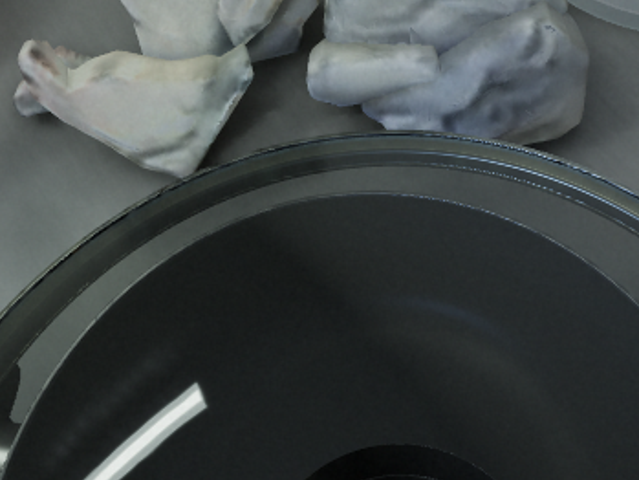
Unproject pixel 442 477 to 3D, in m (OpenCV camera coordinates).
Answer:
(0.025, 0.047, 0.113)

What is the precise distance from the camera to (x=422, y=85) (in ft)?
1.129

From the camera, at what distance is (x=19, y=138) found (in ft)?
1.336

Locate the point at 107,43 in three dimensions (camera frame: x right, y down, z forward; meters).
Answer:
(-0.139, -0.132, 0.435)

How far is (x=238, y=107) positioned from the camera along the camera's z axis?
15.60 inches

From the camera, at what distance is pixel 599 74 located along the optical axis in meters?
0.371

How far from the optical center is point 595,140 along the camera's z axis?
0.350 metres

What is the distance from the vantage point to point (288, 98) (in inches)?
15.53

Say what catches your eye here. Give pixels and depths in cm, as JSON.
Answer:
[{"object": "crumpled white cloth", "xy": [486, 43], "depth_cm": 32.9}]

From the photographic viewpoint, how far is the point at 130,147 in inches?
14.52

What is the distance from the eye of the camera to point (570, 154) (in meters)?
0.348
